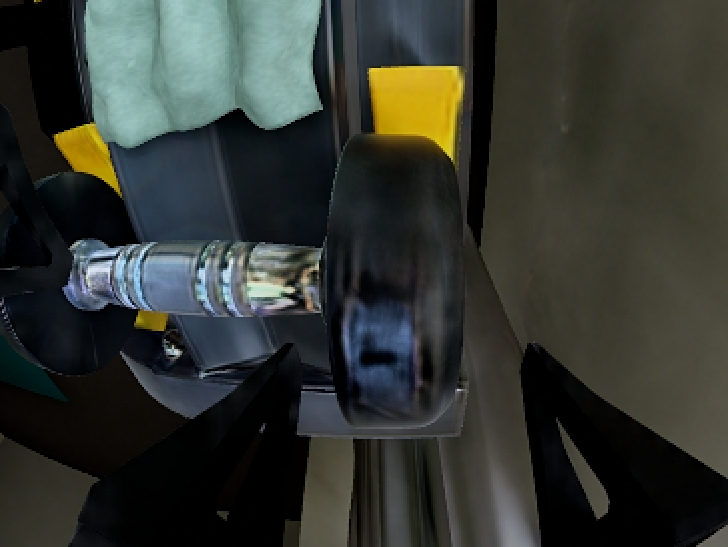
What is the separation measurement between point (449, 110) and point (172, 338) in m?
0.26

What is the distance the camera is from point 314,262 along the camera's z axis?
0.13 m

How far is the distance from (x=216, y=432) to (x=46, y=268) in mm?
113

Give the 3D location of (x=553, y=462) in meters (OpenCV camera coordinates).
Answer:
(0.052, 0.055, 0.085)

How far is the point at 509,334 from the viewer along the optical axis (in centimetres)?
60.4

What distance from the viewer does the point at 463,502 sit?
385 millimetres

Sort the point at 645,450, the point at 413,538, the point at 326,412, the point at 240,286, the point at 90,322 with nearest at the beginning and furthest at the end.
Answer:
1. the point at 645,450
2. the point at 240,286
3. the point at 90,322
4. the point at 326,412
5. the point at 413,538

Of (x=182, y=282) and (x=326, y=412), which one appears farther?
(x=326, y=412)

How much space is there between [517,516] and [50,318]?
445 mm

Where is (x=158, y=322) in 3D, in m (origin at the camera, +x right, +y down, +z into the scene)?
(-0.145, 0.035, 0.230)

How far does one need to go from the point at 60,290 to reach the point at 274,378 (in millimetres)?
142

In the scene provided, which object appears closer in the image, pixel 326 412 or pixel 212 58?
pixel 212 58

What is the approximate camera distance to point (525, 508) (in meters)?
0.33

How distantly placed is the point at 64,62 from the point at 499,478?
1.14m

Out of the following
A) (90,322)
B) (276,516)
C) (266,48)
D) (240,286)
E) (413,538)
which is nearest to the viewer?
(276,516)

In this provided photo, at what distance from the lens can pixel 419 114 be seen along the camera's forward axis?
0.468 feet

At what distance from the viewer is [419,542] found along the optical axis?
1.466 feet

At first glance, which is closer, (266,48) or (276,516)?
(276,516)

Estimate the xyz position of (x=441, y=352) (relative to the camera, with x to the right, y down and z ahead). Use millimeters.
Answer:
(19, 20, 89)

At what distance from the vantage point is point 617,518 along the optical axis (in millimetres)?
46

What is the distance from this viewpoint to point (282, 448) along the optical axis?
0.319ft

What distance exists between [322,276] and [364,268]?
0.135 feet

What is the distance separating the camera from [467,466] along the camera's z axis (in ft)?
1.37
